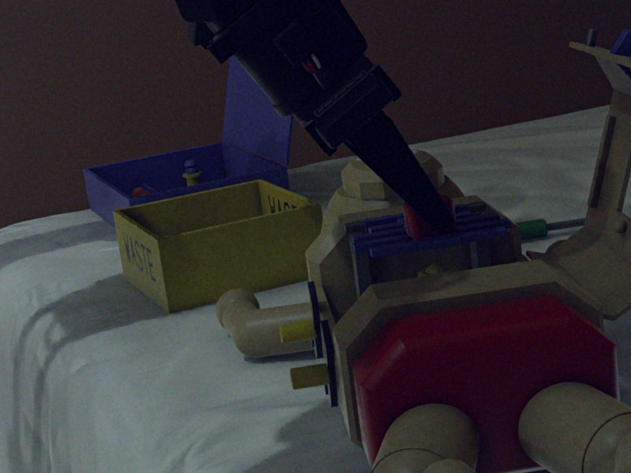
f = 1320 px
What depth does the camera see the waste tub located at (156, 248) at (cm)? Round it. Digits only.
95

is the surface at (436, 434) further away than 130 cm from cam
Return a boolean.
false

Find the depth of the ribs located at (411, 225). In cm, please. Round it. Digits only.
72

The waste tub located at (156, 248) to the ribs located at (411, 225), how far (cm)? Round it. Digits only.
29

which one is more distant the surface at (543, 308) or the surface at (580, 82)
surface at (580, 82)

